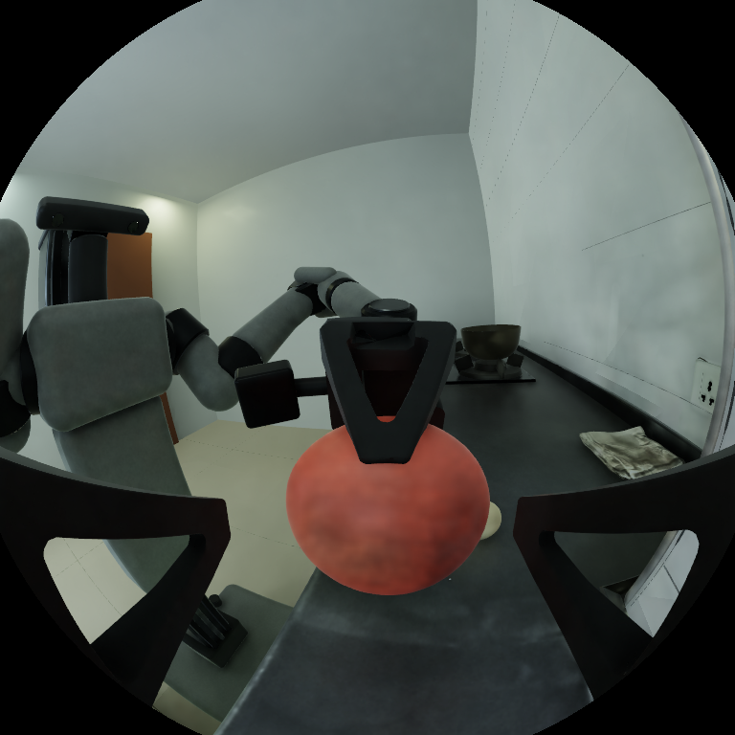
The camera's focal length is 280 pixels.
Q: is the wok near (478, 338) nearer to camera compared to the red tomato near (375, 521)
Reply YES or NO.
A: NO.
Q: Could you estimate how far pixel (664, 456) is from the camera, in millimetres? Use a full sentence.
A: Along the camera's viewing axis, pixel (664, 456) is 225 millimetres out.
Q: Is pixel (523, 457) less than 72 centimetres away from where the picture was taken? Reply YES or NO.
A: YES.
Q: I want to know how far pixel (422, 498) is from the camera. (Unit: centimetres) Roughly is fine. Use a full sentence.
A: Seen from the camera, pixel (422, 498) lies at a depth of 7 centimetres.
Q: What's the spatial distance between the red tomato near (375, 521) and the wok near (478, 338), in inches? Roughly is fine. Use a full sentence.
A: distance from the red tomato near (375, 521) to the wok near (478, 338) is roughly 32 inches
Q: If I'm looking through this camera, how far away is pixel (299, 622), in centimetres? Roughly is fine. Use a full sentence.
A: Pixel (299, 622) lies at roughly 16 centimetres from the camera.
